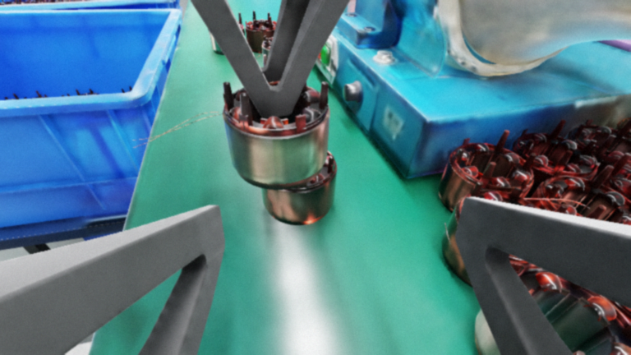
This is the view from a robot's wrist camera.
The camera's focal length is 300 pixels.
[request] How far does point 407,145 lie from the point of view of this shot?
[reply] 21.3 cm
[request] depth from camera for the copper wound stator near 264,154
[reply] 12.6 cm
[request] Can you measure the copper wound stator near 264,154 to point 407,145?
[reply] 12.3 cm
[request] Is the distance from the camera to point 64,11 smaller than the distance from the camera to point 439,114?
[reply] No
